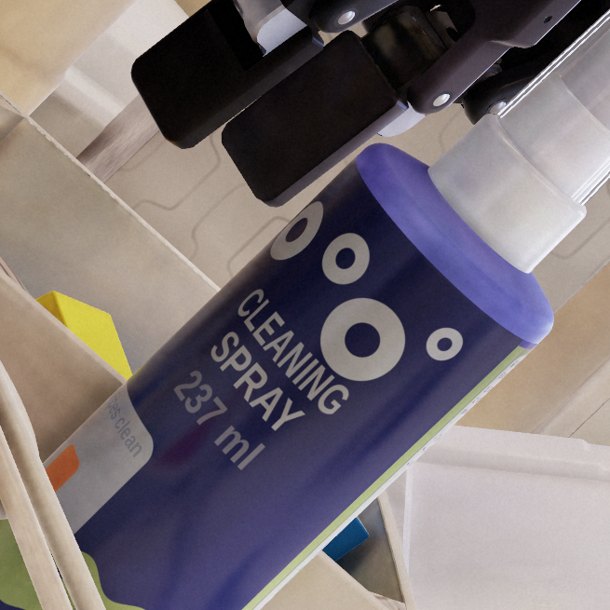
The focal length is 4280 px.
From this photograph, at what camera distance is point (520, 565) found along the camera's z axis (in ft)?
3.733

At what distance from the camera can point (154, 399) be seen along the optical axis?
818 millimetres

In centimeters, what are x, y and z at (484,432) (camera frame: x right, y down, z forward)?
(5.2, 3.7, 124.7)

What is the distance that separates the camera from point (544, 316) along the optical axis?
2.675 feet

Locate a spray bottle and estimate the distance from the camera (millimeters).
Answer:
(447, 281), 799 millimeters

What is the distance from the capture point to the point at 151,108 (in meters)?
0.882

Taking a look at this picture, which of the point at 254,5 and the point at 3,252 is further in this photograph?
the point at 3,252

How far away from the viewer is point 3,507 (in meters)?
0.749

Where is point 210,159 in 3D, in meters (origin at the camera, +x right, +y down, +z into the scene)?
(-0.025, -0.037, 1.104)

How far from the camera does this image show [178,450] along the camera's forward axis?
31.97 inches

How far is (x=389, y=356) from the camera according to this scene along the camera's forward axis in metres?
0.803

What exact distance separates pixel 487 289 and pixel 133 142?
1.110 ft

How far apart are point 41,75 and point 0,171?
10.6 centimetres

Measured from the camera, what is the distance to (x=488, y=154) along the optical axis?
0.809 m

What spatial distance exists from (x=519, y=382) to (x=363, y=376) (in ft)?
1.713

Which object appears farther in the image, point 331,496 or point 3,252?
point 3,252

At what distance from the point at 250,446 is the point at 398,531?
13.14 inches
